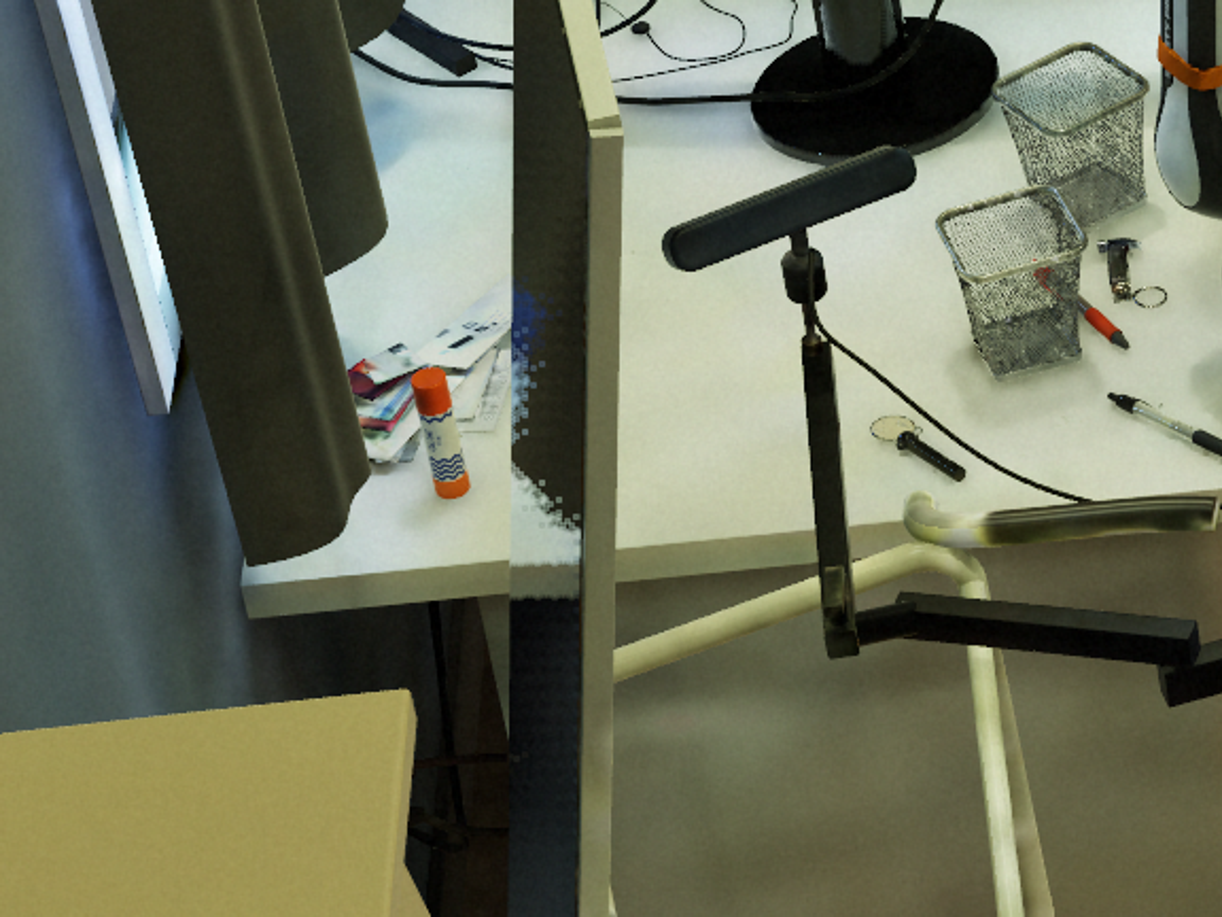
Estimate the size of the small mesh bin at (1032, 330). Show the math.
True span ≈ 13.6 cm
Edge pixels: (997, 195), (1058, 367)
Span in the image = √((1058 − 997)² + (367 − 195)²) = 182 px
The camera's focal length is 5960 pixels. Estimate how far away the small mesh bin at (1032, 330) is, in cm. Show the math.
Depth = focal length × true span ÷ span in the image = 5960 × 13.6 ÷ 182 = 445.4 cm
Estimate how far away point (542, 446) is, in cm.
354.1
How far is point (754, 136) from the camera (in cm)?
476.7
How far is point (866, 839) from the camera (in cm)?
459.5
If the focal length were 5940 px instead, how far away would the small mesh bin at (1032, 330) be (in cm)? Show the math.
Depth = focal length × true span ÷ span in the image = 5940 × 13.6 ÷ 182 = 443.9 cm
